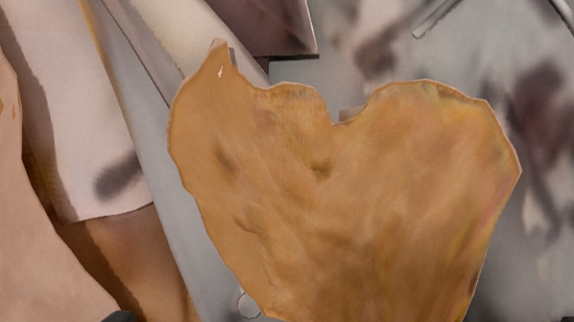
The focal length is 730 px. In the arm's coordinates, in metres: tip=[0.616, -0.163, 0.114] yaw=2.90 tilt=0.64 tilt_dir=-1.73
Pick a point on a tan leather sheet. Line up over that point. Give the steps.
Tan leather sheet: pixel (419, 161)
Going straight down, the gripper lands at: (362, 301)
Offset right in the picture ≈ 0.014 m
Offset up in the picture ≈ 0.035 m
Picture right, in the arm's axes = (cos(yaw), sin(yaw)) = (cos(2.90), sin(2.90)) = (-0.971, 0.239)
Picture up, in the arm's axes = (-sin(yaw), cos(yaw)) = (-0.239, -0.971)
Move = offset right × picture right + offset up × picture up = 0.014 × (-0.971, 0.239) + 0.035 × (-0.239, -0.971) = (-0.022, -0.031) m
Target = tip + move = (0.616, -0.163) + (-0.022, -0.031) = (0.594, -0.194) m
Distance to move = √((-0.022)² + (-0.031)²) = 0.038 m
Lined up before moving (within 0.02 m)? 0.038 ≥ 0.02, so no
